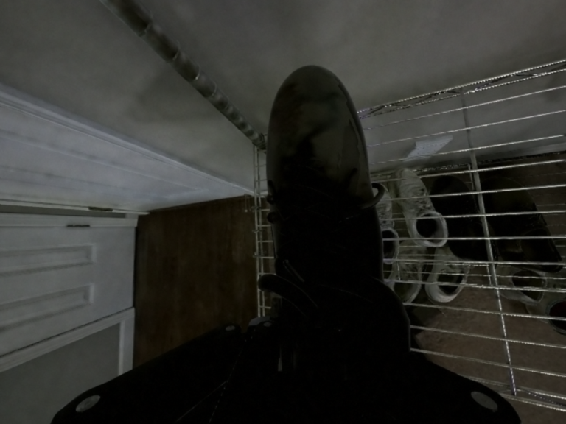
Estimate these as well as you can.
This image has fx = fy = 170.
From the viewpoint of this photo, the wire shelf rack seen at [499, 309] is 20.7cm away.
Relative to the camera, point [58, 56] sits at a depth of 19.7cm.
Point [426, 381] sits 5.5cm from the camera.
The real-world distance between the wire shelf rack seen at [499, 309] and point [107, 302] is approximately 180.8cm.
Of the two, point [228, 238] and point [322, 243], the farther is point [228, 238].
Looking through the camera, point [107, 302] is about 114.5cm away.
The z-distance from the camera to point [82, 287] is 104.9cm.
